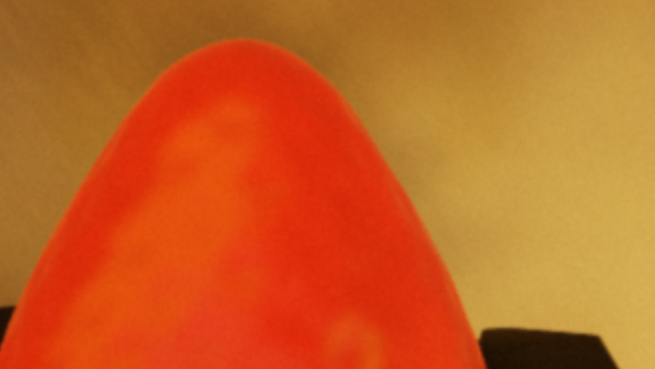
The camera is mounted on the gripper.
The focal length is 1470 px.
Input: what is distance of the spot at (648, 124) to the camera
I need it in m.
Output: Looks like 0.145 meters.
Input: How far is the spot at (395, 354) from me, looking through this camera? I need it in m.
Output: Approximately 0.103 meters.
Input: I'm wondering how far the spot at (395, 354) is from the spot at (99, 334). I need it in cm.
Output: My estimate is 2.1 centimeters.
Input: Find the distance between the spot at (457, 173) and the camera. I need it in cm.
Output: Somewhere near 14.9 centimeters.
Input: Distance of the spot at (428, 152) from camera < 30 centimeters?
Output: yes
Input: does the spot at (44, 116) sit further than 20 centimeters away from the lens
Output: no
